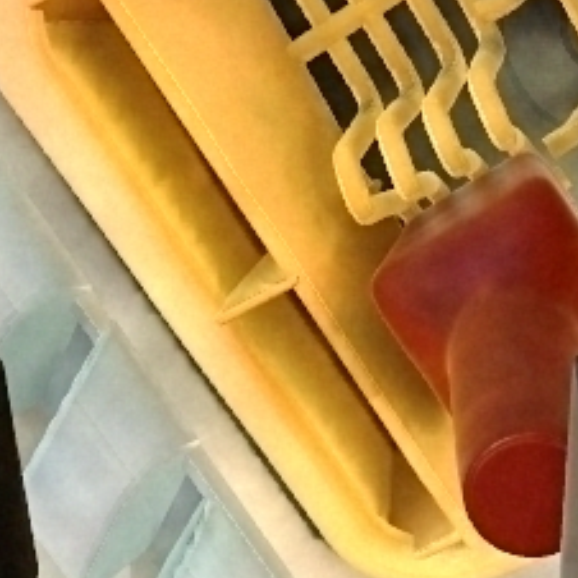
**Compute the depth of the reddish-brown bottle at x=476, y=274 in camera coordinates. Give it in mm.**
164 mm

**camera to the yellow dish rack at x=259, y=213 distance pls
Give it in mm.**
183 mm

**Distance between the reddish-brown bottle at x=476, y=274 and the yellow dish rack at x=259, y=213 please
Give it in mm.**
38 mm

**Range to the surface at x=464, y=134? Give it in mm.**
236 mm

